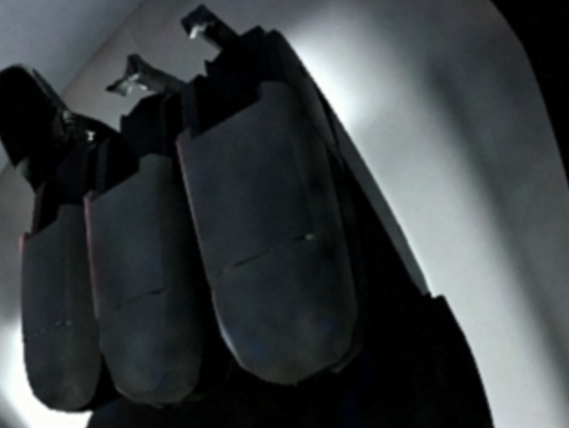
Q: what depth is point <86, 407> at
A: 5.9 cm.
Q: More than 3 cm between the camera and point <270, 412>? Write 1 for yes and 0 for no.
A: 1
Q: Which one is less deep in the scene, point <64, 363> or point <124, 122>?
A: Point <64, 363>.
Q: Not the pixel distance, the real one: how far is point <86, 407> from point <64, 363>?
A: 0.8 cm.
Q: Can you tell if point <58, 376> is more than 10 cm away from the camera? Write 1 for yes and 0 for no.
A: 0
